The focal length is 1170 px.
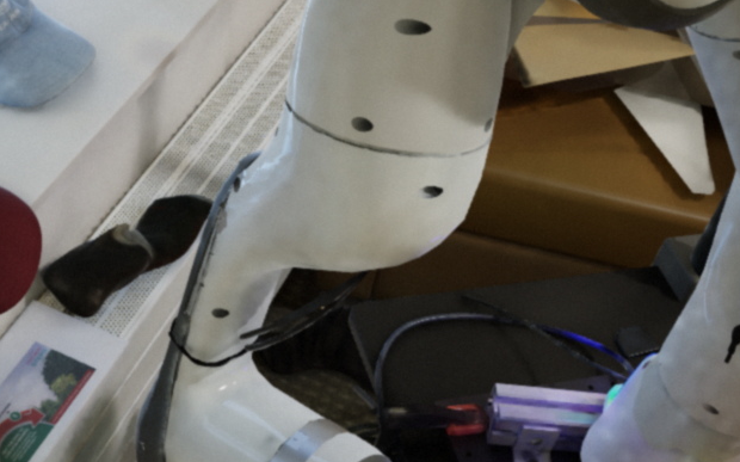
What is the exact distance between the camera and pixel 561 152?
1.90m

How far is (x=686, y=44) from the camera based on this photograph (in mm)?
1906

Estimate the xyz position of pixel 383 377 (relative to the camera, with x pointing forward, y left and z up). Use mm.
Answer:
(1145, -13, -144)

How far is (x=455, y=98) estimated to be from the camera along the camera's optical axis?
567mm

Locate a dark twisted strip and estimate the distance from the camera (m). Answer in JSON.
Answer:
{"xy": [112, 263], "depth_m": 1.272}

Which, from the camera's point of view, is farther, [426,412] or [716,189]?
[716,189]

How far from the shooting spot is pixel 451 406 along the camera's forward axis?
3.640ft

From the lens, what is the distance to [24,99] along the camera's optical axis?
1257 millimetres

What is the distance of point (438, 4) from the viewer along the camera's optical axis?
21.54 inches

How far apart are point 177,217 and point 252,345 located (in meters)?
0.70

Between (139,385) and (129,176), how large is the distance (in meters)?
0.27

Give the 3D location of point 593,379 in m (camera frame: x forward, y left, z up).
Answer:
(1.181, -0.222, -0.148)

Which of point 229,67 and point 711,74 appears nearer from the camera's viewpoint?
point 711,74

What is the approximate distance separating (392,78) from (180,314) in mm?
233

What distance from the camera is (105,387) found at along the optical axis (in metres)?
1.26

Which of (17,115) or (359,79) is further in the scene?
(17,115)

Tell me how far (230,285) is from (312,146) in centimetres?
13.2

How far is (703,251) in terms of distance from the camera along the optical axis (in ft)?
4.15
